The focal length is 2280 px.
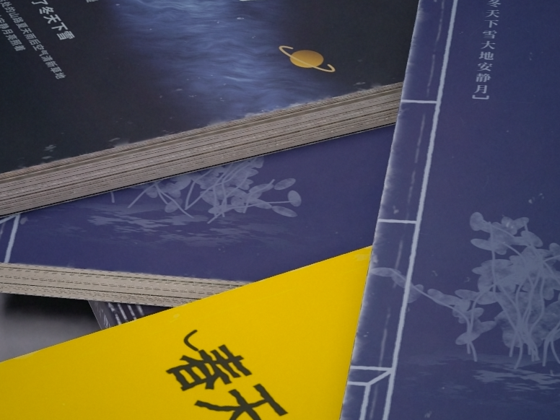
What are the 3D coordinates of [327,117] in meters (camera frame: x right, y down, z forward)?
(0.012, -0.024, 0.584)

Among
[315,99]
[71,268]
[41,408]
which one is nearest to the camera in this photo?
[41,408]

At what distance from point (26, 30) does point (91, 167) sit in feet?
0.193

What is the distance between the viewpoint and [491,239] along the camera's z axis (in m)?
0.515

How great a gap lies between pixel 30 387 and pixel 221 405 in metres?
0.043

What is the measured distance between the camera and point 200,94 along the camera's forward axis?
22.73 inches

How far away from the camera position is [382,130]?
593 millimetres

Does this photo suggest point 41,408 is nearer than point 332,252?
Yes

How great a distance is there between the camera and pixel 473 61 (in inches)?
22.43

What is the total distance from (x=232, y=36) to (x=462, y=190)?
100mm

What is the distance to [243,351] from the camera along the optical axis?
0.504 meters

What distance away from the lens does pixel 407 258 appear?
51.1 cm

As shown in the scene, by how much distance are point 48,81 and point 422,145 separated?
0.330 ft

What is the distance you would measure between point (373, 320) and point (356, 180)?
0.277ft

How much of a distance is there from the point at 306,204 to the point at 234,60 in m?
0.050

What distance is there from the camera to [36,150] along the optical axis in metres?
0.553

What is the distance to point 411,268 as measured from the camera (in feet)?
1.668

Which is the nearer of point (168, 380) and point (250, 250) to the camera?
point (168, 380)

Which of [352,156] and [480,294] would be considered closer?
[480,294]

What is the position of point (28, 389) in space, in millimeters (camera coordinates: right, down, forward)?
(-55, 39, 498)

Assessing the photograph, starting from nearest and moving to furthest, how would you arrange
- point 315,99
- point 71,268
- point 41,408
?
point 41,408, point 71,268, point 315,99

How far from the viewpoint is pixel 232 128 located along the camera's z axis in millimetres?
572

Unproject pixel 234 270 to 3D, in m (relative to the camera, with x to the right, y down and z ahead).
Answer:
(-0.011, 0.014, 0.541)
